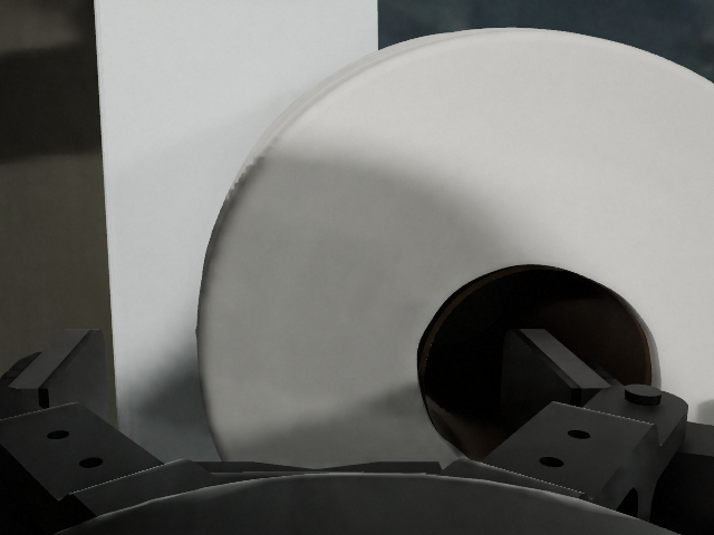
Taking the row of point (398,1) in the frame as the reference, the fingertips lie below it.
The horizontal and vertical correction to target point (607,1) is 9.1 centimetres right and 8.4 centimetres up.
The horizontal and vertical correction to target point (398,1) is 3.0 centimetres right and 8.4 centimetres up.
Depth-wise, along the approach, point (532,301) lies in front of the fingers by 6.1 centimetres.
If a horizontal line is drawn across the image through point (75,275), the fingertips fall below it.
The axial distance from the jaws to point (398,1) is 8.4 centimetres.
